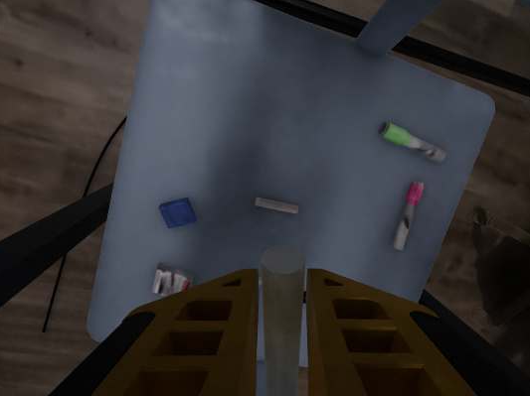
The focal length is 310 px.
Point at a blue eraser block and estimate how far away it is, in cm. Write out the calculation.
Position in the image: (183, 213)
Edges: (163, 216), (192, 209)
Size in the image = √((192 − 163)² + (216 − 209)²) = 30 px
True size ≈ 3.4 cm
Depth = focal length × true size / size in the image = 310 × 3.4 / 30 = 35.1 cm
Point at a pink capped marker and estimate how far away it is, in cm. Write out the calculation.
Position in the image: (400, 236)
Edges: (396, 249), (410, 204)
Size in the image = √((410 − 396)² + (249 − 204)²) = 47 px
True size ≈ 6.5 cm
Depth = focal length × true size / size in the image = 310 × 6.5 / 47 = 42.9 cm
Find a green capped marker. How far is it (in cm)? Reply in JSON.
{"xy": [439, 154], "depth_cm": 40.0}
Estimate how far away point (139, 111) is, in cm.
34.2
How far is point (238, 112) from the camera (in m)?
0.36
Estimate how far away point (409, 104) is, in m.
0.39
